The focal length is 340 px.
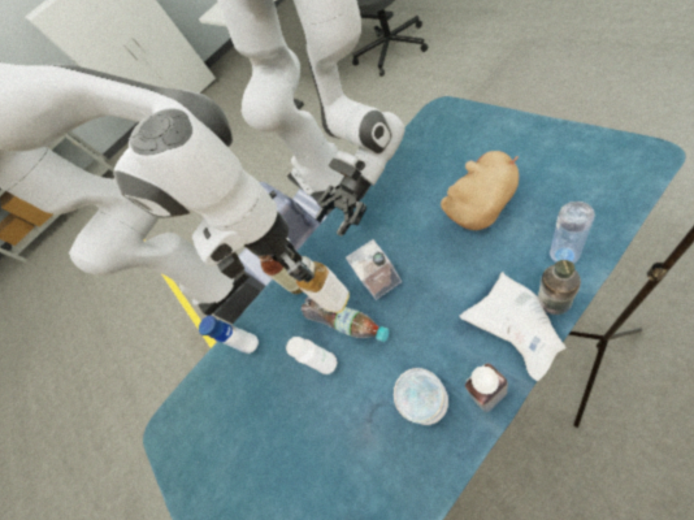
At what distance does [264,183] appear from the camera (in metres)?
1.232

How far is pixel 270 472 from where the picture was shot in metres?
0.758

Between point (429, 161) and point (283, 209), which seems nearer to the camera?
point (429, 161)

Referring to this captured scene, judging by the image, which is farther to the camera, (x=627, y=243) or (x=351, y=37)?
(x=627, y=243)

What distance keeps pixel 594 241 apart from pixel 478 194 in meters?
0.270

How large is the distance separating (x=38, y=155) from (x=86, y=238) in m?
0.180

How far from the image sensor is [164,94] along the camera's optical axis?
469 mm

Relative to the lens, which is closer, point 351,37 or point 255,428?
point 351,37

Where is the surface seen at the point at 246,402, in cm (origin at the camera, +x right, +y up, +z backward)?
(-25.4, -36.0, -86.5)

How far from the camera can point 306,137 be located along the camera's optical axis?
0.938m

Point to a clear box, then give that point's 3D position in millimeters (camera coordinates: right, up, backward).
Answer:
(368,272), at (51, -28, -774)

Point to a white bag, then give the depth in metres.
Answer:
(534, 330), 0.646 metres

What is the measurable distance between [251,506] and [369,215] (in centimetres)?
76.8

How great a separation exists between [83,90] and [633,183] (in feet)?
3.459

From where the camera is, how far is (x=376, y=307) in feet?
2.790

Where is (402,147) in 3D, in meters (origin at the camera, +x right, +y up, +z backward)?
(0.182, 0.367, -1.087)

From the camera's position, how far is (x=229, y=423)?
2.806 feet

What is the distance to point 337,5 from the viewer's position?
0.578 m

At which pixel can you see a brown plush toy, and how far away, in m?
(475, 202), 0.748 m

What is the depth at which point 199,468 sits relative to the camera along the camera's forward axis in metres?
0.828
